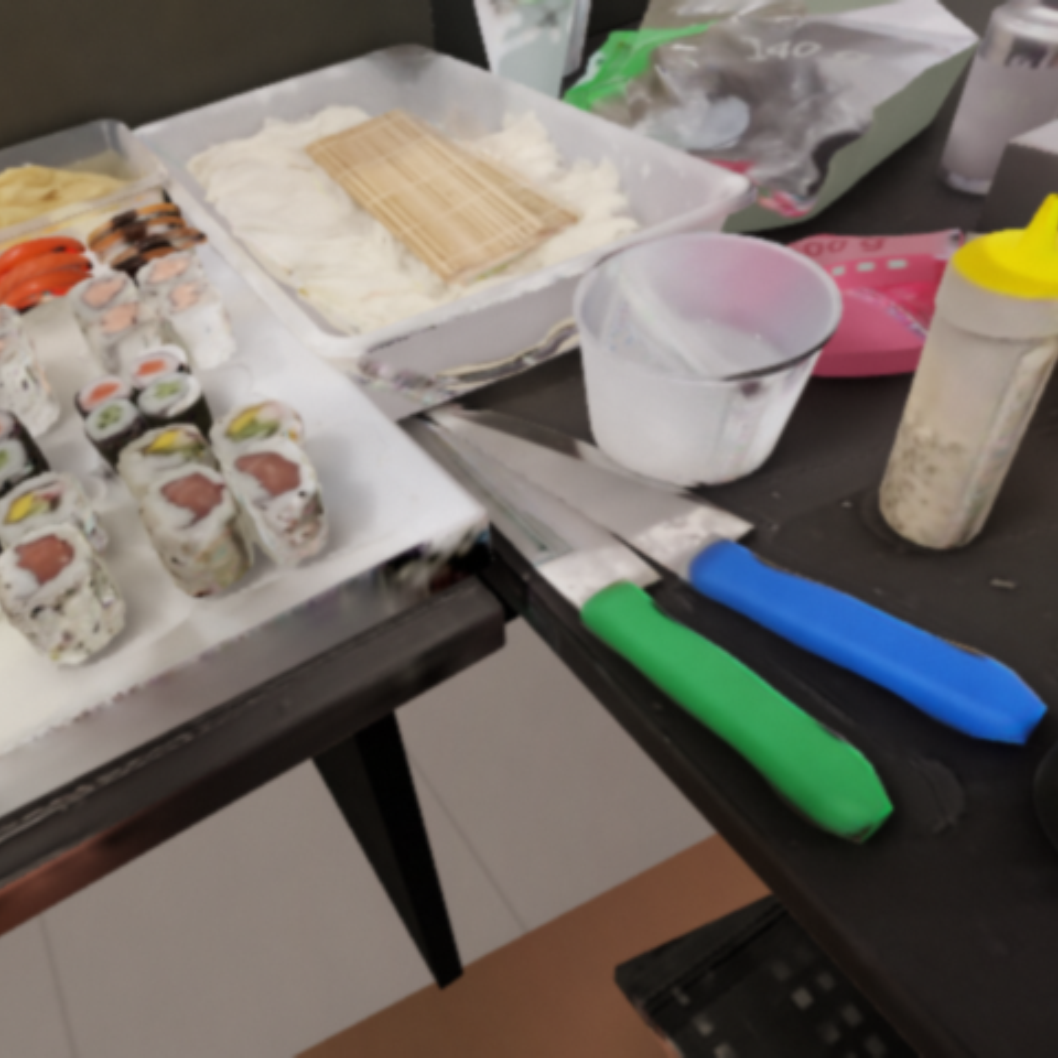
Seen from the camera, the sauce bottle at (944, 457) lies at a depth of 362 mm.
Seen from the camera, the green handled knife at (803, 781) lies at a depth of 307 mm.
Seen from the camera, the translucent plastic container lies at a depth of 500 mm.
